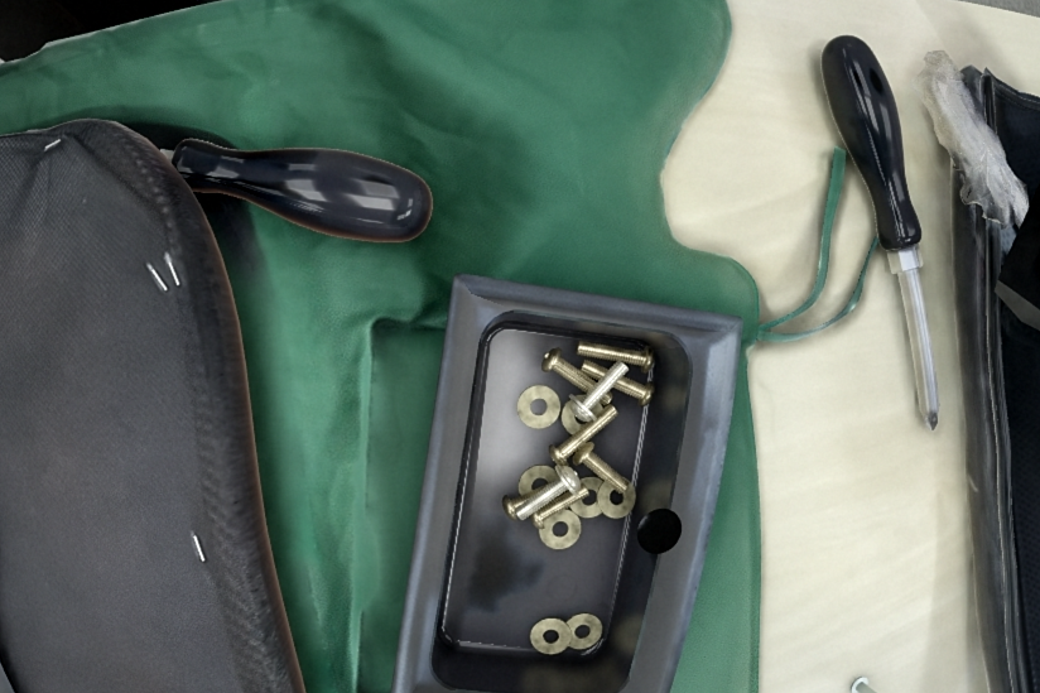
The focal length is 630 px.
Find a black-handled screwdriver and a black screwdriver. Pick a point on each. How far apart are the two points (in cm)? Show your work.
Black-handled screwdriver: pixel (872, 136), depth ≈ 23.6 cm
Black screwdriver: pixel (396, 213), depth ≈ 22.6 cm
Difference in the image plane ≈ 22.1 cm
Depth difference = 23.6 − 22.6 = 1.0 cm
Distance = √(difference in the image plane² + depth difference²) = √(22.1² + 1.0²) = 22.1 cm
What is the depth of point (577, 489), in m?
0.226
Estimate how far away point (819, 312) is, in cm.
25.4
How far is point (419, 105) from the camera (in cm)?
26.2
